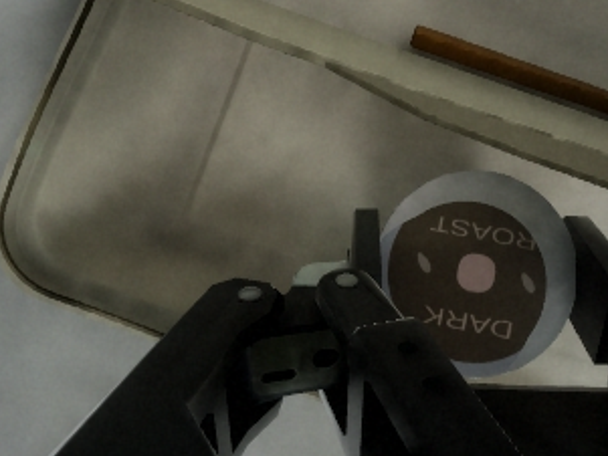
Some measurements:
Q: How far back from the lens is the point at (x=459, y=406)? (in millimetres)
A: 81
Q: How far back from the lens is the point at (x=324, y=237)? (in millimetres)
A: 214
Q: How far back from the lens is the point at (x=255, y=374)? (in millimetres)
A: 118
